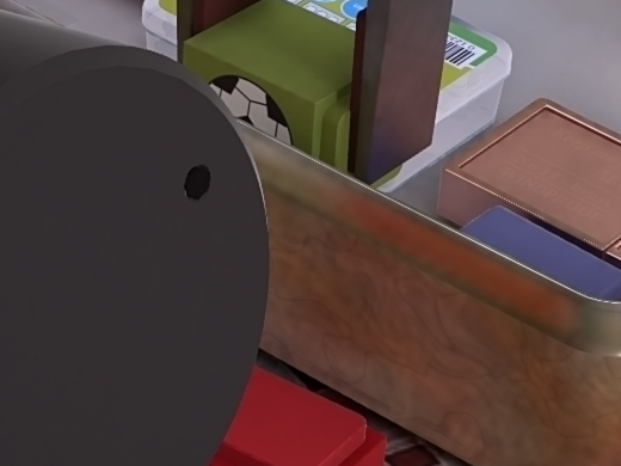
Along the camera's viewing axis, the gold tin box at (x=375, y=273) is 28 inches out.
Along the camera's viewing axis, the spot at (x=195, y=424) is 15 inches out.
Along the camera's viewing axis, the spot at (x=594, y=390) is 27 inches out.
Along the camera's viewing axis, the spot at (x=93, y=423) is 15 inches out.
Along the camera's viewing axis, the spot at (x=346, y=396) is 29 inches out.
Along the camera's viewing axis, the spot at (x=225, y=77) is 29 inches out.
